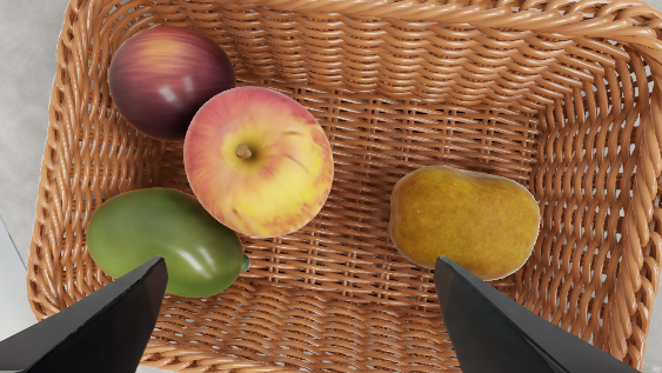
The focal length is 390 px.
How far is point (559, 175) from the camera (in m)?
0.20
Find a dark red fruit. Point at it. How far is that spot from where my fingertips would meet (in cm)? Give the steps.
Where the fingertips would meet: pixel (302, 271), depth ≈ 12.9 cm
Dark red fruit: pixel (173, 86), depth ≈ 18.7 cm
Forward = object depth - fingertip depth = 18.7 - 12.9 = 5.8 cm
Right of the fingertips ≈ -6.3 cm
Down from the fingertips ≈ -8.0 cm
Straight-line distance = sqrt(forward^2 + right^2 + down^2) = sqrt(5.8^2 + (-6.3)^2 + (-8.0)^2) = 11.7 cm
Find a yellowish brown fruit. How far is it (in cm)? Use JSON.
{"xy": [468, 218], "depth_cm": 17.4}
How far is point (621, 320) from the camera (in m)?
0.16
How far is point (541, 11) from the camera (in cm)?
16.9
